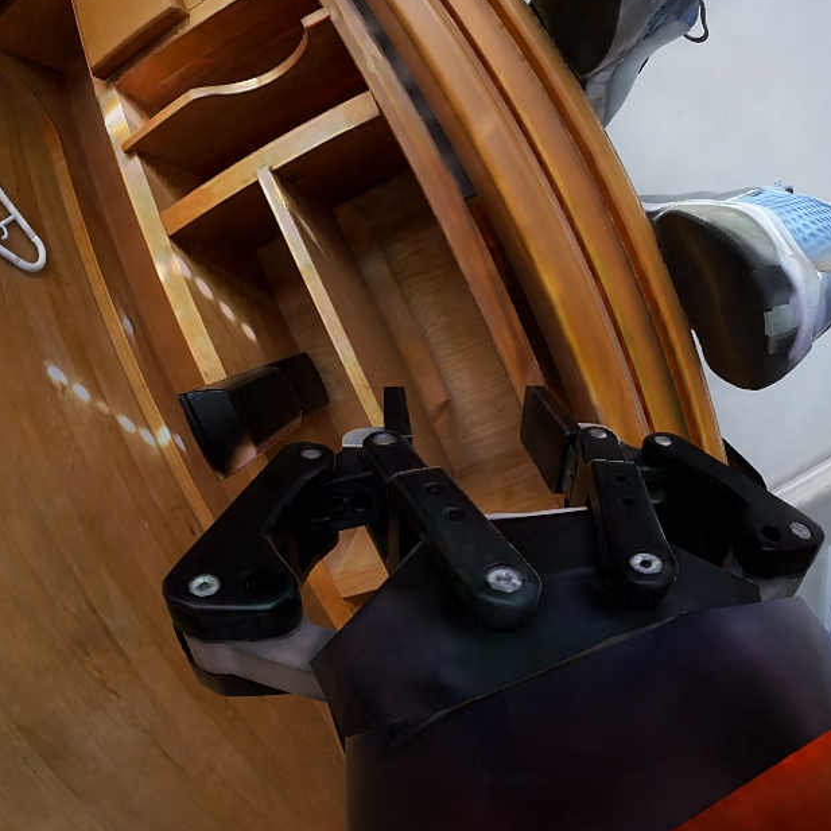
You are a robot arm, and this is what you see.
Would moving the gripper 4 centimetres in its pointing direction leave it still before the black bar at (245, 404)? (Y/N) Y
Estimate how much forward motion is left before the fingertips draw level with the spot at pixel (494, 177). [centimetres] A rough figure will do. 6 centimetres
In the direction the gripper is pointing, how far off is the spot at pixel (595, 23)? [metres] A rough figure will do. 0.06 metres
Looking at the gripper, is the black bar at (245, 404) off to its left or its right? Left
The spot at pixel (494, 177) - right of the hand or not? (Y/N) Y
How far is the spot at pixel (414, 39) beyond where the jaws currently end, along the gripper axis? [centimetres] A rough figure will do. 8 centimetres
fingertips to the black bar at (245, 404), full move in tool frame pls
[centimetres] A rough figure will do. Left: 10 centimetres, down: 4 centimetres, forward: 9 centimetres
